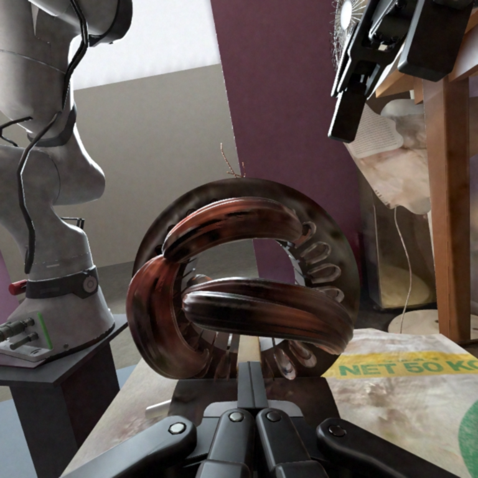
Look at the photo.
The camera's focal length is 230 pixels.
Lining the jaws up with the motor stator located at (292, 345) requires a translation of 31 millimetres to the right and 7 millimetres up.
In this image, the point at (185, 414) sits on the gripper's left.
The gripper is lined up with the point at (156, 350) once it moves 51 millimetres to the left and 14 millimetres up.
Compared with the jaws, the point at (300, 346) is off to the right.
From the hand camera's perspective, the point at (185, 414) is offset from the gripper centerline by 25 millimetres down.
Moving straight along its axis, the tool tip reaches the level of the motor stator located at (292, 345) after 34 millimetres.
